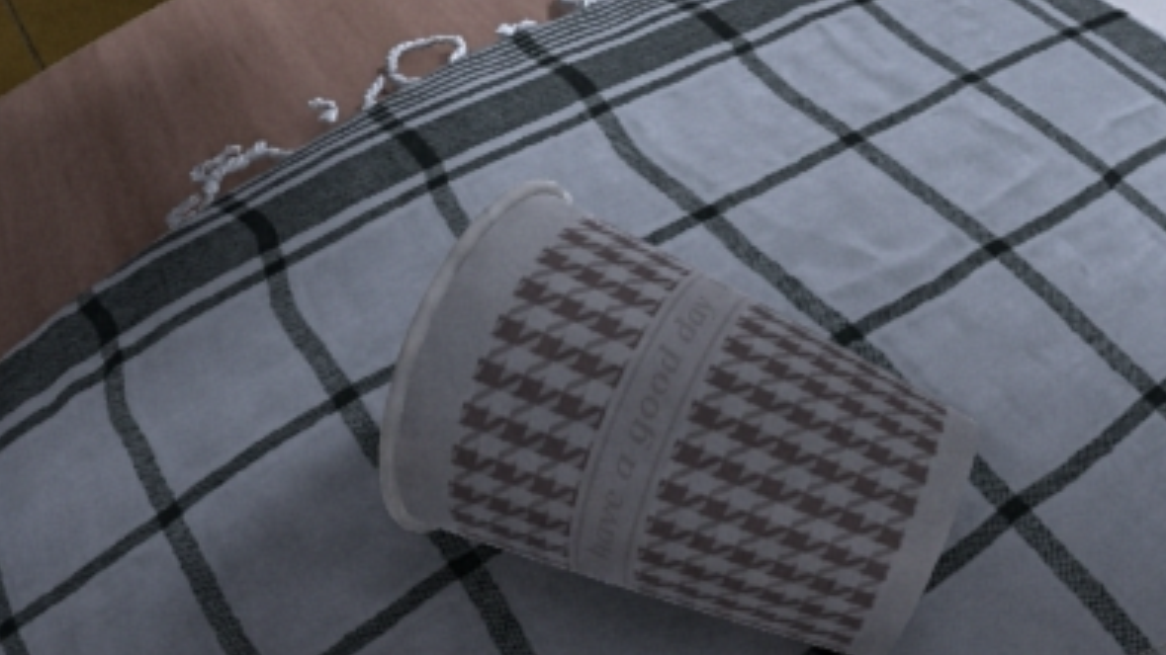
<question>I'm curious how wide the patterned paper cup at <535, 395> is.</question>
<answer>0.057 m.</answer>
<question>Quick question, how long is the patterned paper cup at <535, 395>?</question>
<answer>0.096 m.</answer>
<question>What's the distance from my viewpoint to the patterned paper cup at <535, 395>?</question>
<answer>0.158 m.</answer>
